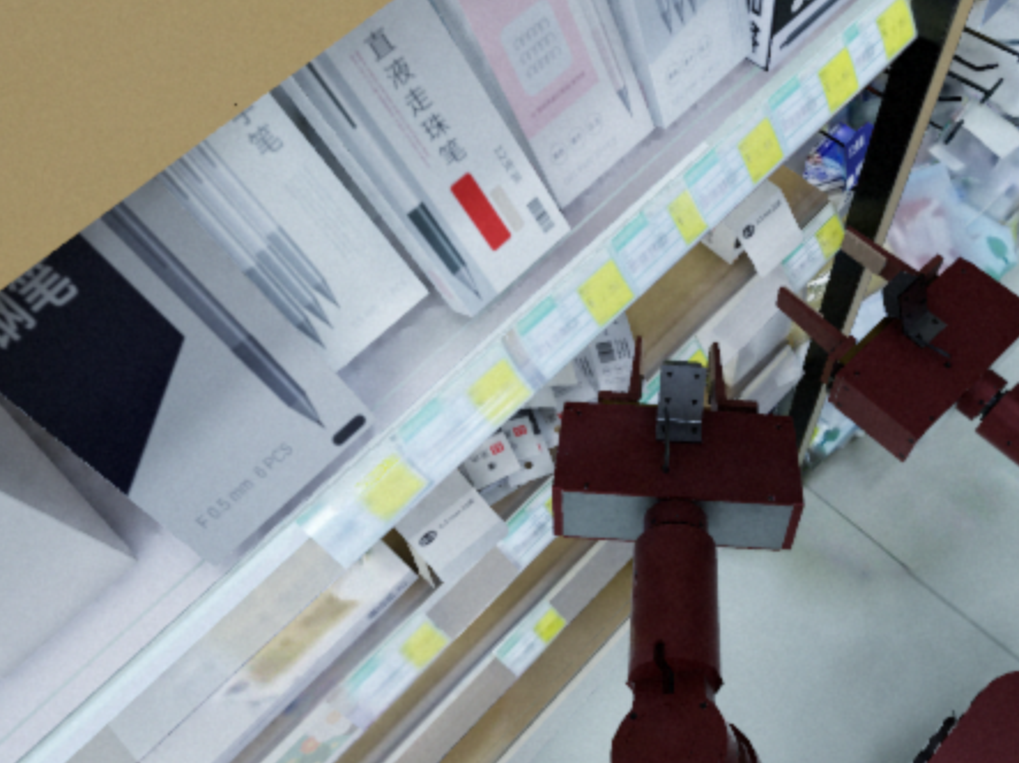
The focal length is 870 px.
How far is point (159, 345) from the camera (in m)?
0.358
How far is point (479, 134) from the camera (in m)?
0.415
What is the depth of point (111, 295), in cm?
34.4
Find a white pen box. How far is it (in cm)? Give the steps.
Pixel: (417, 168)
Edges: (370, 204), (496, 109)
Size in the image = √((496 - 370)² + (204 - 109)²) = 158 px
True size ≈ 7.5 cm
Depth = focal length × true size / size in the image = 870 × 7.5 / 158 = 41.3 cm
